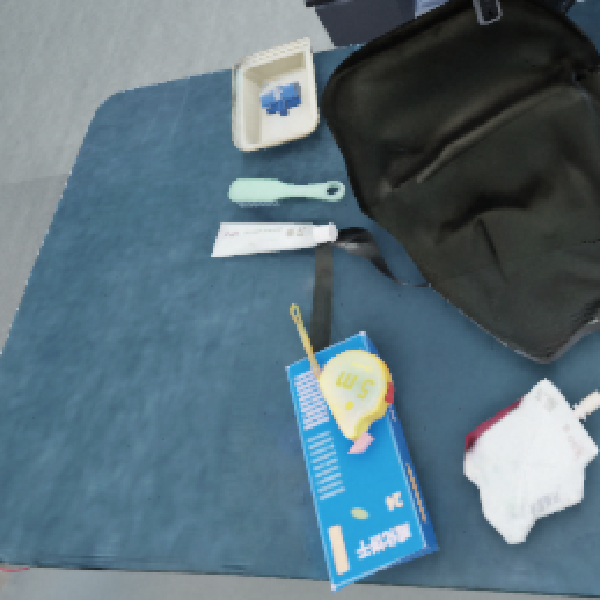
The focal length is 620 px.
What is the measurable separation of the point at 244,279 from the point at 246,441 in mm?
204

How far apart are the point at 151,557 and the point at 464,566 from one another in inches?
13.35

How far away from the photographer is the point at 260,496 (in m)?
0.718

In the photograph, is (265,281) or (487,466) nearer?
(487,466)

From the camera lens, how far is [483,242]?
650 mm

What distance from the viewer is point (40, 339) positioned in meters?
0.949

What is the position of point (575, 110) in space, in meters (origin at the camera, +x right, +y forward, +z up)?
(0.295, 0.599, 0.202)

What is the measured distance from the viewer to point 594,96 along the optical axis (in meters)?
0.606

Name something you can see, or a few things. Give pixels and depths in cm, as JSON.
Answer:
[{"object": "yellow tape measure", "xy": [369, 383], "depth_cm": 61.6}, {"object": "white toothpaste tube", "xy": [249, 242], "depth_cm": 83.8}, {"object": "blue cookie box", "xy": [378, 529], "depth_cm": 59.9}, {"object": "beige food container", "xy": [251, 79], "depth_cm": 94.2}, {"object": "black backpack", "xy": [487, 174], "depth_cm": 65.3}]

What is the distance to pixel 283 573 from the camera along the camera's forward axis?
0.679 meters

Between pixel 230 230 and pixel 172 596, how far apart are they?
39.65 inches

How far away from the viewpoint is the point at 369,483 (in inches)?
24.30

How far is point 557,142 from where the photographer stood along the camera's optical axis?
619 mm

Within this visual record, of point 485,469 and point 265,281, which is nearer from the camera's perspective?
point 485,469

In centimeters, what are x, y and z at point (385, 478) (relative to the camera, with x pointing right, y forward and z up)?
(8.6, 61.2, -16.1)

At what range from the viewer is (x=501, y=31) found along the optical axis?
0.547m

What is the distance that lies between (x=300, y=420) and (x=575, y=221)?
0.357 meters

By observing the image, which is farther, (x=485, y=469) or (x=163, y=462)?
(x=163, y=462)
